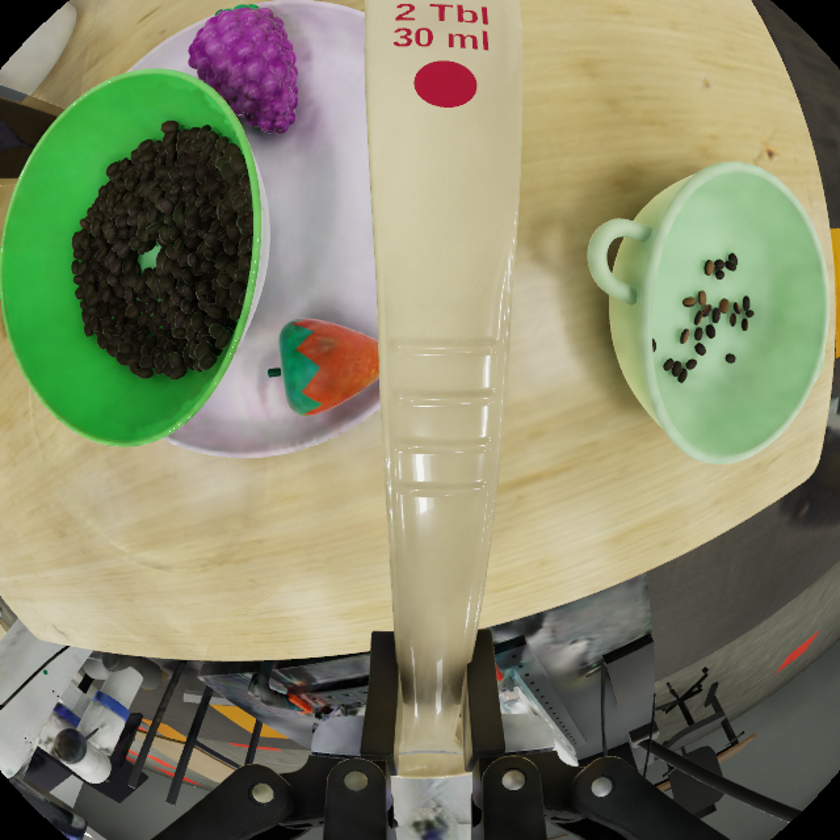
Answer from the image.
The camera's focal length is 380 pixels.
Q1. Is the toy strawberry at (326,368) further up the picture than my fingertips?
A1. yes

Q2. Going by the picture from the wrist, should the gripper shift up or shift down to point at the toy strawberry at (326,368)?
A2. up

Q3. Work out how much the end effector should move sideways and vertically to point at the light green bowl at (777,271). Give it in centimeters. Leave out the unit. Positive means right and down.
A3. [21.9, -12.7]

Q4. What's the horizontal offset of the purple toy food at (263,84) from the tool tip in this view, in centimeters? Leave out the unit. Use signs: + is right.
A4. -6.9

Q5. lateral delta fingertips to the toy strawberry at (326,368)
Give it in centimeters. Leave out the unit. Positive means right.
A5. -4.1

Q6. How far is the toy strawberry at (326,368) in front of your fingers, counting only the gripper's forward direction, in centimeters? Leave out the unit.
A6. 8.1

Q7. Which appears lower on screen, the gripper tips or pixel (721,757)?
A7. pixel (721,757)

